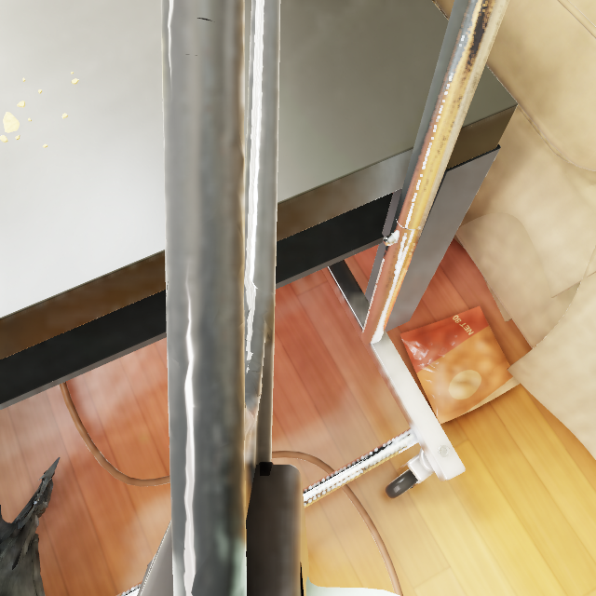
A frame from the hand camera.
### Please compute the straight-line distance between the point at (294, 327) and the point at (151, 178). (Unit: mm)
466mm

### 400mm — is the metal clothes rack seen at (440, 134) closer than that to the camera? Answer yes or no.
Yes

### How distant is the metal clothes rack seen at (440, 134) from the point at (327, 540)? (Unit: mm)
548mm

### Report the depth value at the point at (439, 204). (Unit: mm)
487mm

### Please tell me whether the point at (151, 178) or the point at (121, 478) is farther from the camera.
The point at (121, 478)

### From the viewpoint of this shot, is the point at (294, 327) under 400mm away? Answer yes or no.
No

